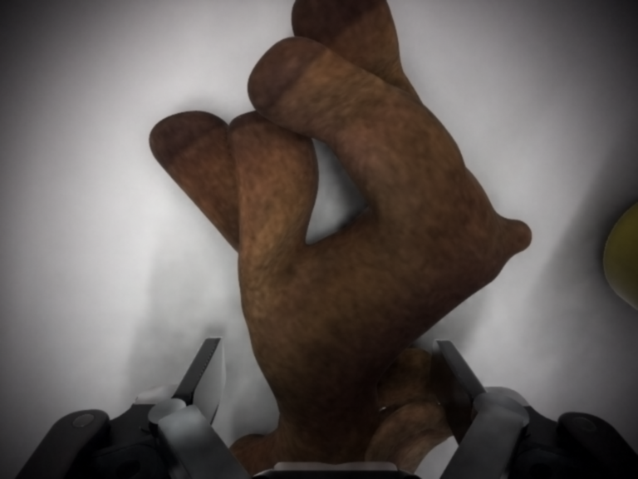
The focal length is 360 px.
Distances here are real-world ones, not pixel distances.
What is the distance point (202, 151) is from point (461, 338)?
0.143m

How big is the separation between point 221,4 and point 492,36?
0.104 metres

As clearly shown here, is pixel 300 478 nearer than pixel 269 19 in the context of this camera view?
Yes

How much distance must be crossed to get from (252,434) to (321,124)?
0.157 meters

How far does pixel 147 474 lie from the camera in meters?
0.101

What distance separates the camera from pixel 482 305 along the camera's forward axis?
168 mm

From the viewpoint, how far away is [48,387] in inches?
7.23

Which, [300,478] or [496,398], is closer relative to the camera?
[300,478]

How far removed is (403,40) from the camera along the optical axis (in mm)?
139

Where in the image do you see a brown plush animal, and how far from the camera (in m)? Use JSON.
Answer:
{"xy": [353, 333], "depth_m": 0.118}

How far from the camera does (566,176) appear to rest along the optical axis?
0.497 feet

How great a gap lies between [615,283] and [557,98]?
0.081 metres

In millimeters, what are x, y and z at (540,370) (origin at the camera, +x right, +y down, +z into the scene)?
(109, 65, 177)

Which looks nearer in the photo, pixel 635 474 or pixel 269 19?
pixel 635 474

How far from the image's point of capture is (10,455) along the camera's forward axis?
0.643ft

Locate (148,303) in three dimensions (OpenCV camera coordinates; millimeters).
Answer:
(-81, 30, 170)

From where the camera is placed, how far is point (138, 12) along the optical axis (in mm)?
137

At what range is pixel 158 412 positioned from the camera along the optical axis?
0.332 feet
